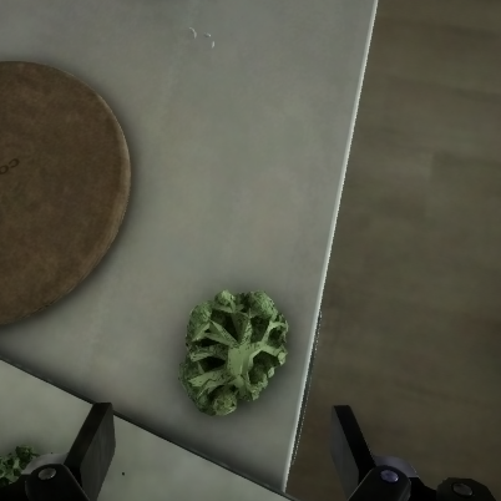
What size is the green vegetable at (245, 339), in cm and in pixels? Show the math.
Real size: about 6.4 cm
Opposite edges: (179, 380), (283, 317)
Apparent size = sqrt((283 - 179)^2 + (380 - 317)^2) = 122 px
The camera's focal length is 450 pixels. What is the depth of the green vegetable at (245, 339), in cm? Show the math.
Distance from the camera = focal length * real size / apparent size = 450 * 6.4 / 122 = 23.6 cm
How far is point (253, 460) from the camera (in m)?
0.240
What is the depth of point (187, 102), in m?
0.299
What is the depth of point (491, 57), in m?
1.350
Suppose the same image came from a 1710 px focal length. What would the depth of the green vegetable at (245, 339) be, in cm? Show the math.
Distance from the camera = focal length * real size / apparent size = 1710 * 6.4 / 122 = 89.7 cm
